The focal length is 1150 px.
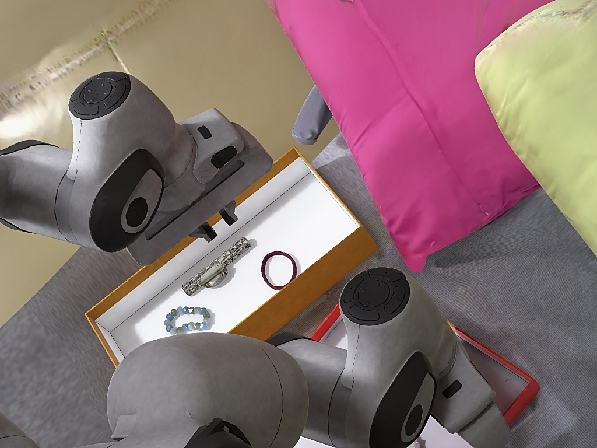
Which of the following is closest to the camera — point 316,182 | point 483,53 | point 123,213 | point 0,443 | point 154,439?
point 154,439

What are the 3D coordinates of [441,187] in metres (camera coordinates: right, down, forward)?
(0.175, -0.045, 1.409)

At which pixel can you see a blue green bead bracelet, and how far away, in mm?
[188, 310], 1543 mm

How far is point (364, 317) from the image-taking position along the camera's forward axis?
108.9 centimetres

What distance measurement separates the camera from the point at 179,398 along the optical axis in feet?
2.65

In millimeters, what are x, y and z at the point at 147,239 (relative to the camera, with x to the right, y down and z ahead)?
(-175, 18, 1328)

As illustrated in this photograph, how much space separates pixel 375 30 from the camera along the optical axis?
1.40 m

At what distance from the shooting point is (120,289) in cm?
154.2

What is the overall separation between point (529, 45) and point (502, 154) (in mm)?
142

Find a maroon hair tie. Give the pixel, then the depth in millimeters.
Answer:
(269, 254), 1540 millimeters

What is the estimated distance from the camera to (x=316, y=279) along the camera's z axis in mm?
1460

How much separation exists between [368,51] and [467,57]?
0.12 metres

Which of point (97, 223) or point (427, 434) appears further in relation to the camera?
point (427, 434)

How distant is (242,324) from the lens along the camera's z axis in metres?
1.44

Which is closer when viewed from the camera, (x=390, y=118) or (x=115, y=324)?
(x=390, y=118)

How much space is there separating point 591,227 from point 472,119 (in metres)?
0.20

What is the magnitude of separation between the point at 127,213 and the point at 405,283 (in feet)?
0.96

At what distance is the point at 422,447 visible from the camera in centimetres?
133.5

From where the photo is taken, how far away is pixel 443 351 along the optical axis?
1.17 m
